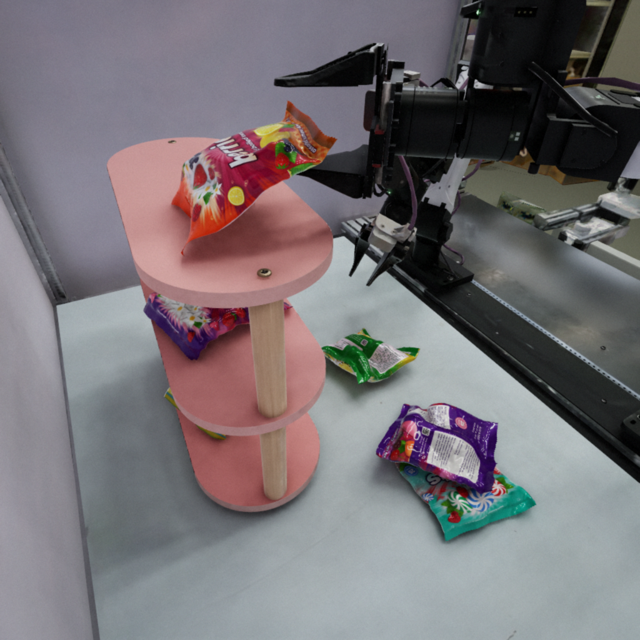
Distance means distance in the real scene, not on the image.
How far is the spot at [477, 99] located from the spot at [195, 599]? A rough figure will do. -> ~59 cm
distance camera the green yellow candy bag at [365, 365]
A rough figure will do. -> ~70 cm
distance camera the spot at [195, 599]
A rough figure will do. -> ~48 cm
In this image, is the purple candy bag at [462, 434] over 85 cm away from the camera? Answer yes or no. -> no
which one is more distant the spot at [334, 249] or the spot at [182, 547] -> the spot at [334, 249]
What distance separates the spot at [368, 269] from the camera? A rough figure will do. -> ~103 cm
